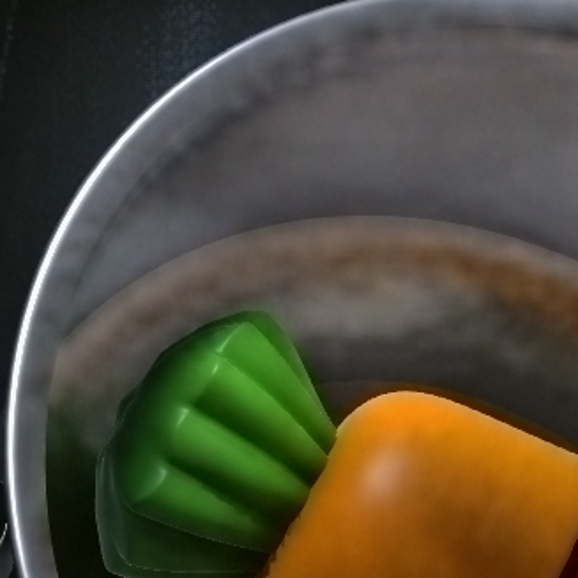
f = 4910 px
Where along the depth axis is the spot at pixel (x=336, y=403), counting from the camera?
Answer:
~551 mm.
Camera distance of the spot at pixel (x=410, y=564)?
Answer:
~501 mm.
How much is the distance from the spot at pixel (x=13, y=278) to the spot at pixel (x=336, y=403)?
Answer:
~39 mm.
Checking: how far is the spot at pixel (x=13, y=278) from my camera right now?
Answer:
~546 mm.
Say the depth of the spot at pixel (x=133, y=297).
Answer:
~541 mm.
